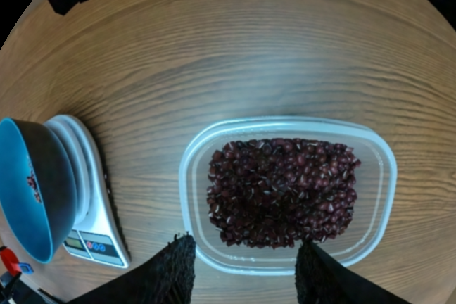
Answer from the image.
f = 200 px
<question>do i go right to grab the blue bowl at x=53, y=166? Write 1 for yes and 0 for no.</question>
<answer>0</answer>
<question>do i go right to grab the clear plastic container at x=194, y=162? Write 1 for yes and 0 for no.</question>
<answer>0</answer>
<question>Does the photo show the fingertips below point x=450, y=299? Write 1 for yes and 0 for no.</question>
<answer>0</answer>
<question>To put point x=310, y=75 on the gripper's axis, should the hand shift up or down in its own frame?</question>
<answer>up</answer>
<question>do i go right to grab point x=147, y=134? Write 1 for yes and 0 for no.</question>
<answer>0</answer>
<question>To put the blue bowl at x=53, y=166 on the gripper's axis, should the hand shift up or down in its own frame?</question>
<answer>up</answer>
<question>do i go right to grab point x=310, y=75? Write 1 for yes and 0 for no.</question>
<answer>1</answer>
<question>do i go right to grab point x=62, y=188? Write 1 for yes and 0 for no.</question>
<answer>0</answer>
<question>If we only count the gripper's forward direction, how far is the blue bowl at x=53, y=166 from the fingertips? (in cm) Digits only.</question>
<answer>3.5</answer>
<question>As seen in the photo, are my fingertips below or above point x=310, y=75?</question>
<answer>below</answer>
